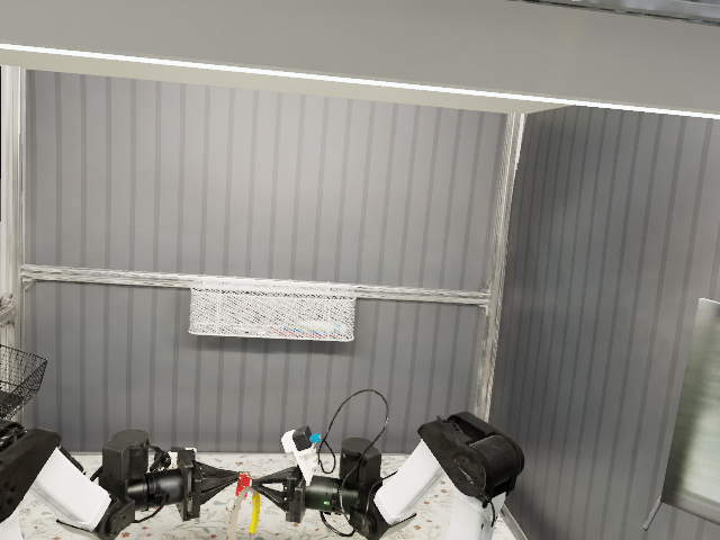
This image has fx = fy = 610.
camera distance: pixel (x=660, y=10) less than pixel (x=196, y=272)?
Answer:
Yes.
Which is closer: pixel (x=621, y=503), pixel (x=210, y=428)?
Answer:
pixel (x=621, y=503)
Is pixel (x=578, y=361) farther from the camera than pixel (x=426, y=125), or is it the other way around?
Answer:
pixel (x=426, y=125)
Depth to pixel (x=365, y=244), please. Give it in metres. Leave out the unit.
Answer:
1.57
Quick check: how far is pixel (x=621, y=503) from pixel (x=365, y=244), in metres? Leave out the unit.
Answer:
0.83
How distant is pixel (x=210, y=428) from pixel (x=660, y=10), in metres? Leave out the unit.
Answer:
1.43
